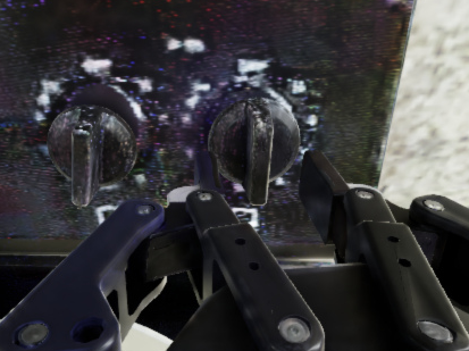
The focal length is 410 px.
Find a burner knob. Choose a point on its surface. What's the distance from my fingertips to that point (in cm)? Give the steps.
Where the fingertips would meet: pixel (256, 171), depth ≈ 17.2 cm
Burner knob: pixel (250, 136), depth ≈ 17.5 cm
Forward = object depth − fingertip depth = 17.5 − 17.2 = 0.3 cm
Right of the fingertips ≈ -0.2 cm
Down from the fingertips ≈ -1.5 cm
Distance = √(forward² + right² + down²) = √(0.3² + (-0.2)² + (-1.5)²) = 1.5 cm
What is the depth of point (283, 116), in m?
0.180
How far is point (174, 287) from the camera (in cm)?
31.6
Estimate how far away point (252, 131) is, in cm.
16.9
